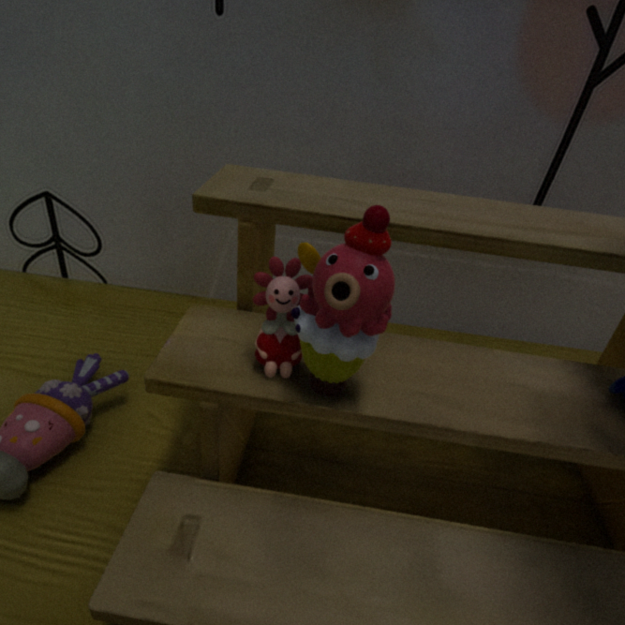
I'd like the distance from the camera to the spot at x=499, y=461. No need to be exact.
12 inches
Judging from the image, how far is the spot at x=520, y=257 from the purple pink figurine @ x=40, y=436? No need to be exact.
11 inches
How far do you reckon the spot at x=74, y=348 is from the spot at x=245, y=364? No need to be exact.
9 inches
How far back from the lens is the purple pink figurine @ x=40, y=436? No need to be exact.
10 inches
